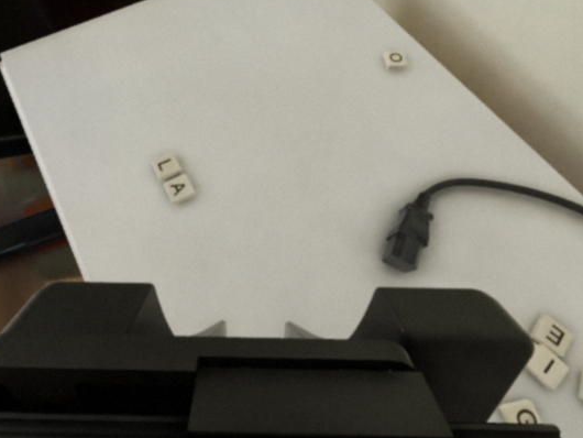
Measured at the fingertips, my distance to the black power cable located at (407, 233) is 4.8 inches.
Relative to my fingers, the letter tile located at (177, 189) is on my left.
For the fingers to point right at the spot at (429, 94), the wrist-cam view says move up.
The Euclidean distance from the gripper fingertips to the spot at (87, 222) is 5.9 inches.
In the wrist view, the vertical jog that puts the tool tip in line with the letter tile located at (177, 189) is 1.2 inches up.
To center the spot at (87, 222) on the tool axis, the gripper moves 4.9 inches left and 0.4 inches up.
